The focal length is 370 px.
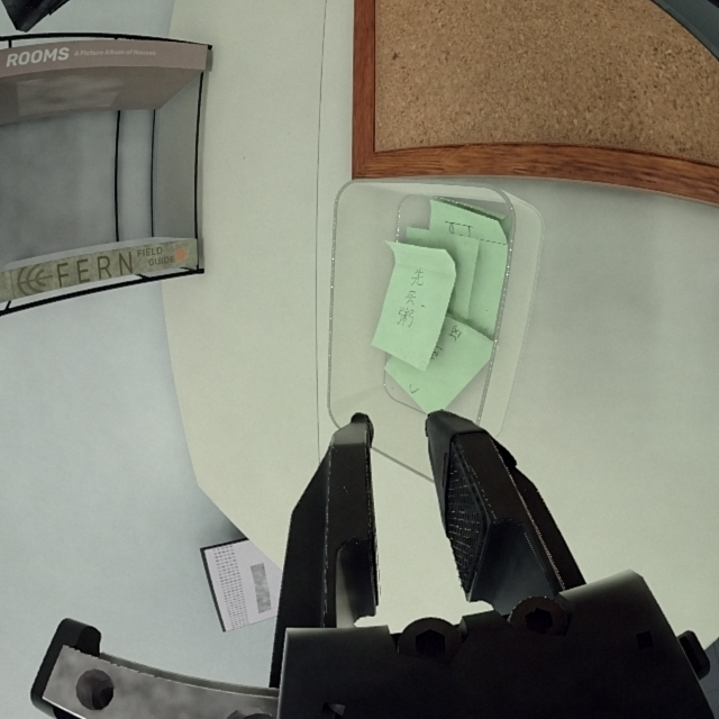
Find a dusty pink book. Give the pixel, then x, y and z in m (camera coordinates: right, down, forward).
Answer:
(116, 82), at (-0.295, -0.336, 0.287)

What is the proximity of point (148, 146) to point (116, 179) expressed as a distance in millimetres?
81

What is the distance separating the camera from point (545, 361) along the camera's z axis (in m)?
0.186

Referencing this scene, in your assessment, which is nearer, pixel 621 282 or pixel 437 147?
pixel 621 282

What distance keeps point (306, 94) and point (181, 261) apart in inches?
9.75

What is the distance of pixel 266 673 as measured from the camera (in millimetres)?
1133

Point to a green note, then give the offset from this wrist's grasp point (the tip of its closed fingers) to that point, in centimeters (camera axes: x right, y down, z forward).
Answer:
[400, 320], offset (1.4, -4.2, 12.1)

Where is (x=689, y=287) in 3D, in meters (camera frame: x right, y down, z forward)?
(0.156, -0.034, 0.122)

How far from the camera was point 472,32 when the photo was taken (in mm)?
140

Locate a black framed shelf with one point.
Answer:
(173,208)

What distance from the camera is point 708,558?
0.415ft

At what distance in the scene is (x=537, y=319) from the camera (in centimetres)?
18.4

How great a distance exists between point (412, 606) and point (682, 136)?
43.5cm

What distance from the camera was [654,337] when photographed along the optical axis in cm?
14.1

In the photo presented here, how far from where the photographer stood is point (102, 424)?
53.5 centimetres

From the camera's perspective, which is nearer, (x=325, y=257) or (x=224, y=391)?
(x=325, y=257)

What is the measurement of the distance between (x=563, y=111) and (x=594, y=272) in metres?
0.082

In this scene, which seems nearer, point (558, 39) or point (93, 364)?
point (558, 39)

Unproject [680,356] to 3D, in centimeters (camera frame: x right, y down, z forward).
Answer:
(15.8, -0.1, 13.3)

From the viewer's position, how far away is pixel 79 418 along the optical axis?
0.498 meters
